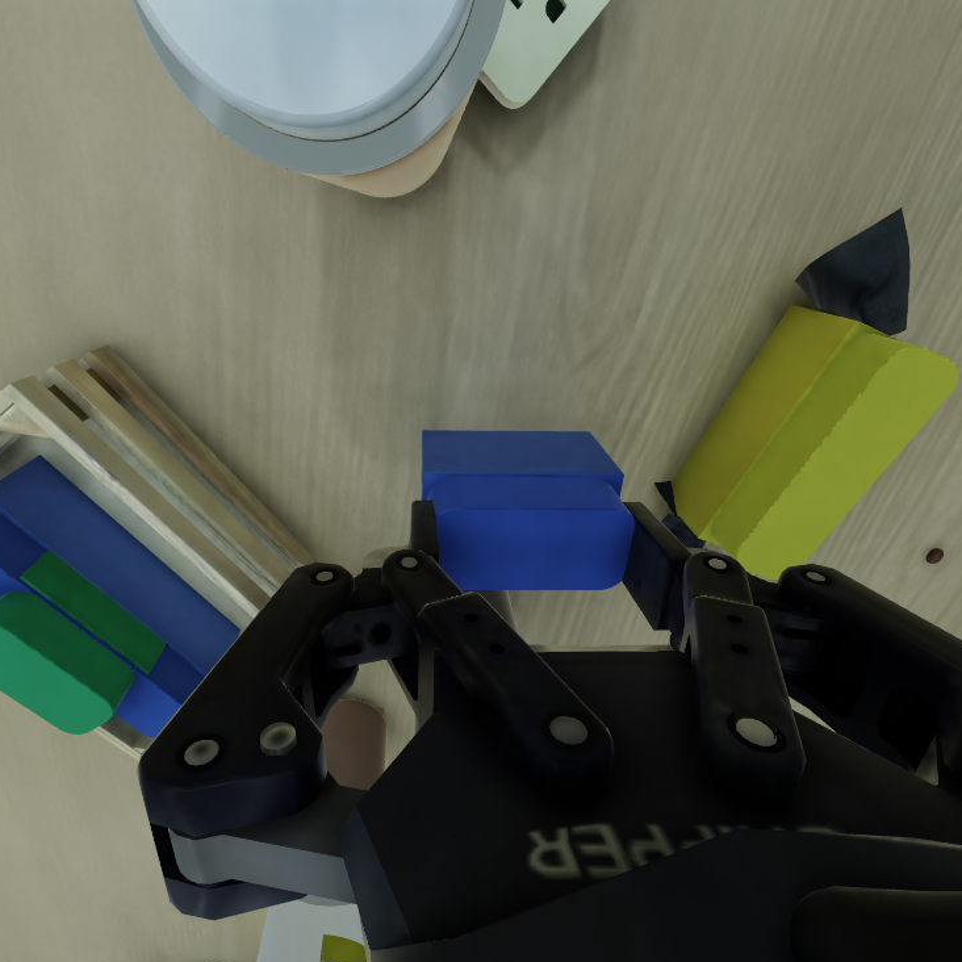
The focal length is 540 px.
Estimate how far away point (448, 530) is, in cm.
15.3
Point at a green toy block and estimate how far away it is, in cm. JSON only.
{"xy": [59, 673], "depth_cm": 20.3}
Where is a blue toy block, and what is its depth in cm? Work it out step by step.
Position in the image: (526, 528)
Edge pixels: (435, 509), (627, 509)
Apparent size = 627 - 435 = 192 px
Actual size ≈ 5.4 cm
Depth = focal length × actual size / apparent size = 540 × 5.4 / 192 = 15.2 cm
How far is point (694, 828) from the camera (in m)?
0.066
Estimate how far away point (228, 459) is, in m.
0.250
